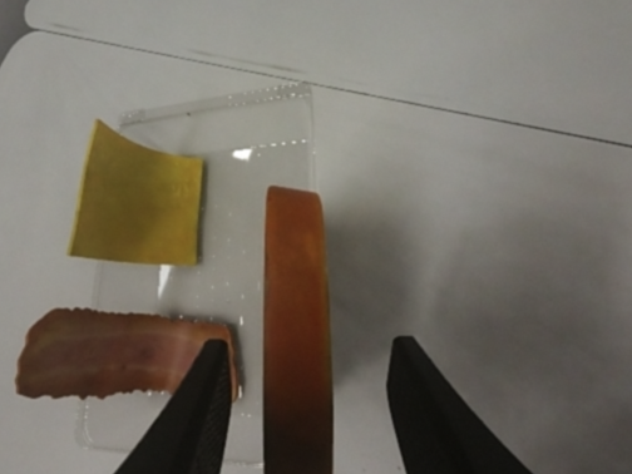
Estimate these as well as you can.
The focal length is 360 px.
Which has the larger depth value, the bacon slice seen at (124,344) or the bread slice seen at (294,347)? Probably the bacon slice.
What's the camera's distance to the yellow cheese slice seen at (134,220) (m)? It's about 0.23 metres away.
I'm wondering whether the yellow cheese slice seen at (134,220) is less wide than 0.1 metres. yes
